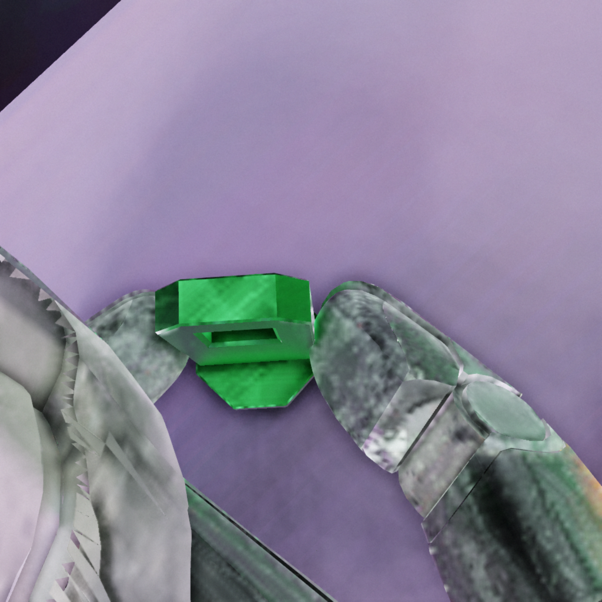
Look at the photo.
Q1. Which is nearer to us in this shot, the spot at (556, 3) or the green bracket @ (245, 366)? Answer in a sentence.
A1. Between the spot at (556, 3) and the green bracket @ (245, 366), the one that comes first in depth is the green bracket @ (245, 366).

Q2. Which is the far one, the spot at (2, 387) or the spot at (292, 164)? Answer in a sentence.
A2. Of the two, the spot at (2, 387) and the spot at (292, 164), the farther is the spot at (292, 164).

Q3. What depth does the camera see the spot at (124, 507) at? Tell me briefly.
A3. The depth of the spot at (124, 507) is 1.9 cm.

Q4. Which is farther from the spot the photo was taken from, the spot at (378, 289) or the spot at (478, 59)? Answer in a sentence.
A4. Between the spot at (378, 289) and the spot at (478, 59), the greater distance from the camera belongs to the spot at (478, 59).

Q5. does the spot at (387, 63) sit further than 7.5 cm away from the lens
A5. yes

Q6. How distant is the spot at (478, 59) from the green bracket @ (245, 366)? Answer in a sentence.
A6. The real-world distance between the green bracket @ (245, 366) and the spot at (478, 59) is approximately 8.4 cm.

